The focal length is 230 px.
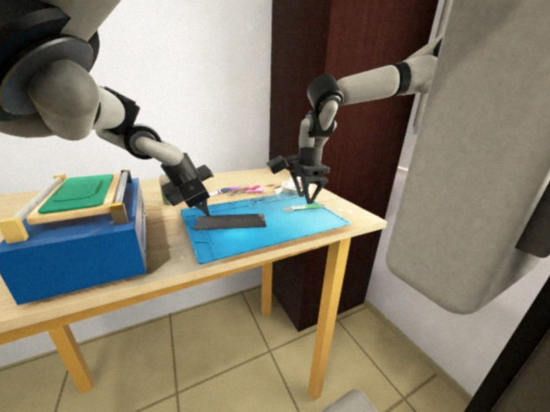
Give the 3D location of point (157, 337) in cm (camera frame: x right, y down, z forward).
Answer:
(-59.7, 67.3, 118.2)

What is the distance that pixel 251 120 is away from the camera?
3.659 ft

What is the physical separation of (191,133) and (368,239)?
1.00 m

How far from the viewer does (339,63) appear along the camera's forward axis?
2.483ft

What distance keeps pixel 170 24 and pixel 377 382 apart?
167.9 cm

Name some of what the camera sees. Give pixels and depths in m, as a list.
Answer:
- blue screen separator machine (39, 255): 0.299 m
- blue silicone mat (294, 224): 0.552 m
- black phone screen (260, 221): 0.553 m

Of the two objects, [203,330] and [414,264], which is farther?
[203,330]

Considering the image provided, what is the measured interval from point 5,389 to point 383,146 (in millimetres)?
1869

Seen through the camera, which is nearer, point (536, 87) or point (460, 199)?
point (536, 87)

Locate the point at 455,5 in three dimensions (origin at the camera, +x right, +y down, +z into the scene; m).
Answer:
(0.132, -0.147, 0.169)

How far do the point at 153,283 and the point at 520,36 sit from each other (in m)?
0.47

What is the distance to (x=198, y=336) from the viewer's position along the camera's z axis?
1192 millimetres

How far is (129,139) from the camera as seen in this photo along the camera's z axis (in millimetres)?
392

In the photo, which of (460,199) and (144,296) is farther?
(144,296)

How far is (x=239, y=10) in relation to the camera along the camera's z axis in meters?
0.93

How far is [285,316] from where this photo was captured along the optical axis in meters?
1.32

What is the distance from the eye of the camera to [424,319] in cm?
107.4

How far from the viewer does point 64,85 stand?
13.6 cm
